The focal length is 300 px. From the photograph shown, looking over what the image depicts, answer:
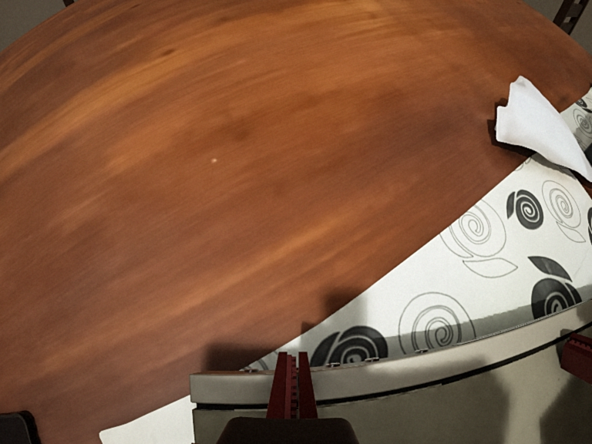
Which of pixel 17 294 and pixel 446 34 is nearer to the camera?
pixel 17 294

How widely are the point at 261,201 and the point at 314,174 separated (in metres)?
0.046

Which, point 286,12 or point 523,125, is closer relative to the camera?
point 523,125

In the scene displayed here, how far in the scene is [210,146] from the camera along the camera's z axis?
0.245 meters

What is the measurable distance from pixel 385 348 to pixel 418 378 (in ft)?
0.151

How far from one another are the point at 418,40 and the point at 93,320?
0.472m

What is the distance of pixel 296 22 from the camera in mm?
339

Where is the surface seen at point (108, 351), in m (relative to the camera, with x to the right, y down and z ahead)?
(-0.134, 0.092, 0.172)

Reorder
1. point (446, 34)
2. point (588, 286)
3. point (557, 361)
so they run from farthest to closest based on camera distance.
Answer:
1. point (446, 34)
2. point (588, 286)
3. point (557, 361)

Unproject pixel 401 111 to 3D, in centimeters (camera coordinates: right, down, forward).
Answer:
(10.3, -10.7, 26.5)

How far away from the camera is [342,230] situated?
0.212 metres

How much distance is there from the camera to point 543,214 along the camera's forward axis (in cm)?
21.5

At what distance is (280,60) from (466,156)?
21.9 cm

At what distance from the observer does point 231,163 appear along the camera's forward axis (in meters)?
0.237

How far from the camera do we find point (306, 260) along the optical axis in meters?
0.202

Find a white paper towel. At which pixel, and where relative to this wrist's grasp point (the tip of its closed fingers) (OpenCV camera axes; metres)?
(513,127), offset (0.212, -0.160, 0.100)

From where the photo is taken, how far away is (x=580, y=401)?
4.28 inches

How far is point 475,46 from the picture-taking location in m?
0.336
